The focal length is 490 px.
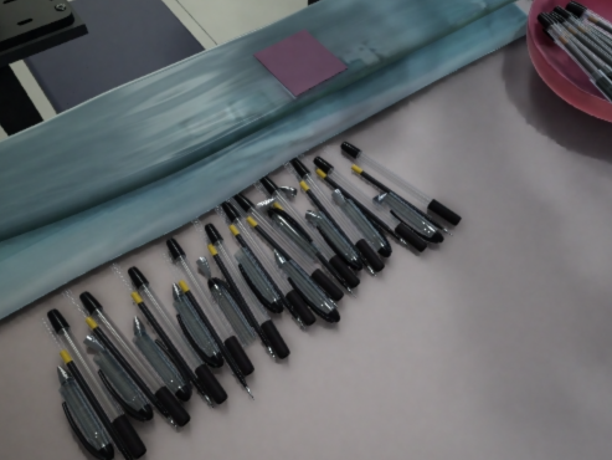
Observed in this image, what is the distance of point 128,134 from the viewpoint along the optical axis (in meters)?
0.396

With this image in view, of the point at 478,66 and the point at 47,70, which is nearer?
the point at 478,66

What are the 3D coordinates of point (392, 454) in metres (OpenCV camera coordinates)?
(0.058, 0.149, 0.323)

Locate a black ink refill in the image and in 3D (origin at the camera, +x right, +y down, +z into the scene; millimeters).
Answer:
(150,394), at (-105, 111, 331)

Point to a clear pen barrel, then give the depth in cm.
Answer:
(414, 193), 41.8 cm

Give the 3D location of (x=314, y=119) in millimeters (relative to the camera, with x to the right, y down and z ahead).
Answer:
(8, -98, 435)

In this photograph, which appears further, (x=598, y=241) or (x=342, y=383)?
(x=598, y=241)

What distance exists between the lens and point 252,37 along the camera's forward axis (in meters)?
0.459

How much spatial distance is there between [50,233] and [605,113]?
471mm

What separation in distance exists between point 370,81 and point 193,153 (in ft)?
0.596

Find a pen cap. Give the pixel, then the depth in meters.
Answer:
(96,445), 0.310 meters

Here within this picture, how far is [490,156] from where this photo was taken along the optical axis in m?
0.452

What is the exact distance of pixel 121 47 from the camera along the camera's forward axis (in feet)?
3.052

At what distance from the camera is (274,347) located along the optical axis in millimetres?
347

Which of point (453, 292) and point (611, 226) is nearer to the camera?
point (453, 292)

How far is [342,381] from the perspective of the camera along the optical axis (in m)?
0.346

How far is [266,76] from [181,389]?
0.271m

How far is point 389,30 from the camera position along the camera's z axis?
47.2 cm

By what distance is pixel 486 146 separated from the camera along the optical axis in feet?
1.502

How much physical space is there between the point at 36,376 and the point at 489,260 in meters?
0.351
